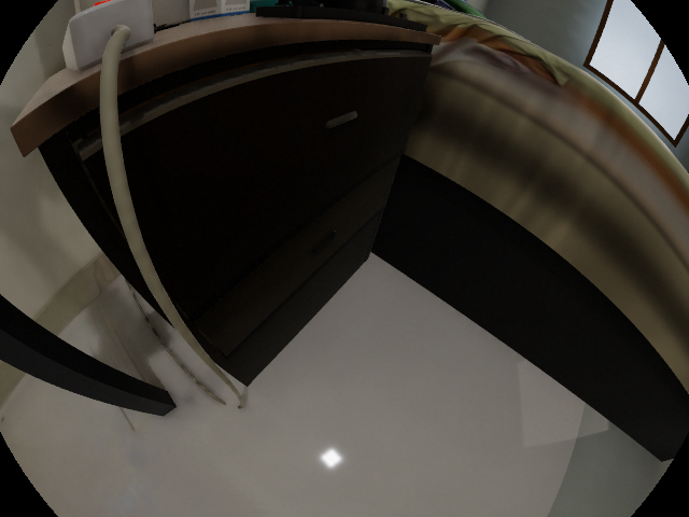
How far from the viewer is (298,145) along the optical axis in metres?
0.204

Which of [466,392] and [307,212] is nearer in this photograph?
[307,212]

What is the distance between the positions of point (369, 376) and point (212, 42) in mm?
579

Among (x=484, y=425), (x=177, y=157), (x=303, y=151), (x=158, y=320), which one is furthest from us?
(x=158, y=320)

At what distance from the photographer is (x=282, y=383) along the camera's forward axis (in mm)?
495

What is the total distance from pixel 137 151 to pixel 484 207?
496mm

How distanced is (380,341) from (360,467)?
0.284m

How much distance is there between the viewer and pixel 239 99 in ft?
0.427

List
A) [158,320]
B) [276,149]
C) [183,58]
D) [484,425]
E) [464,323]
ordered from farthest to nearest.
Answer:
[464,323] > [158,320] > [484,425] > [276,149] > [183,58]

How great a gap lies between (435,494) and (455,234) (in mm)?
560

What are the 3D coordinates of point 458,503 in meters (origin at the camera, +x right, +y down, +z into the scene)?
(0.243, 0.523, 0.358)

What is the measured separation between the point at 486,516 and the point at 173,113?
799 mm

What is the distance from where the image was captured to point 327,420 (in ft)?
1.515

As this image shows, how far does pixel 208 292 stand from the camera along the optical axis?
0.693ft

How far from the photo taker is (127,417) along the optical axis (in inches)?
14.66

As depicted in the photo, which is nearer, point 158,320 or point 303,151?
point 303,151

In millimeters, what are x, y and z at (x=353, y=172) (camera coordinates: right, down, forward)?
(11, -106, 317)

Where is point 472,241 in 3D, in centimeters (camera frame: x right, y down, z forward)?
(26.0, -3.4, 49.8)

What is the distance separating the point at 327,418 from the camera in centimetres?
46.5

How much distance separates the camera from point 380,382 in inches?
20.52

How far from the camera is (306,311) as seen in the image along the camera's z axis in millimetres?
524

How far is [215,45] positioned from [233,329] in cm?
29.0

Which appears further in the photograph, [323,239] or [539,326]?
[539,326]
